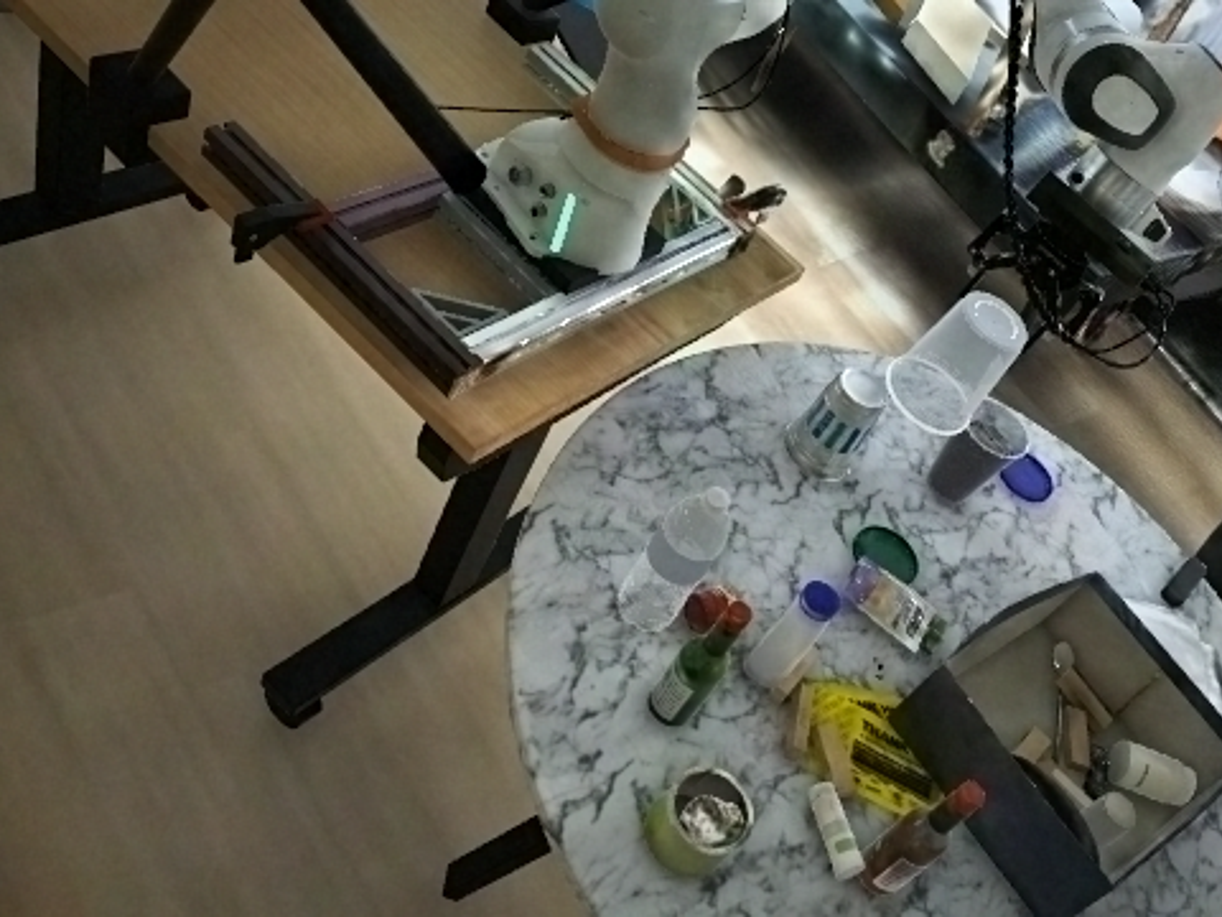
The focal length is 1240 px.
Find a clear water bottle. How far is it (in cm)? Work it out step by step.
Location: (703, 538)
Opposite edges: (646, 545), (699, 580)
Span in pixels = sqrt((699 - 646)**2 + (580 - 545)**2) = 64 px
Physical span ~ 6.2 cm
Distance from the camera = focal length * physical span / span in pixels = 1240 * 6.2 / 64 = 120.1 cm
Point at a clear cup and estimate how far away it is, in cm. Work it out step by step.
Location: (963, 383)
Opposite edges: (906, 417), (1012, 311)
Span in pixels = sqrt((1012 - 906)**2 + (417 - 311)**2) = 150 px
Physical span ~ 16.8 cm
Distance from the camera = focal length * physical span / span in pixels = 1240 * 16.8 / 150 = 138.9 cm
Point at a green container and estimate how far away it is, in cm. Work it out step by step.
Location: (683, 829)
Opposite edges: (659, 862), (739, 782)
Span in pixels = sqrt((739 - 659)**2 + (862 - 782)**2) = 113 px
Physical span ~ 9.9 cm
Distance from the camera = focal length * physical span / span in pixels = 1240 * 9.9 / 113 = 108.6 cm
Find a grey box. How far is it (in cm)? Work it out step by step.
Location: (981, 686)
Opposite edges: (975, 631), (1157, 851)
Span in pixels = sqrt((1157 - 975)**2 + (851 - 631)**2) = 286 px
Physical span ~ 29.8 cm
Distance from the camera = focal length * physical span / span in pixels = 1240 * 29.8 / 286 = 129.2 cm
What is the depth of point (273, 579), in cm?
195.4
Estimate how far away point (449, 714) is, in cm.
194.2
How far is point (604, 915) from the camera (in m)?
1.067
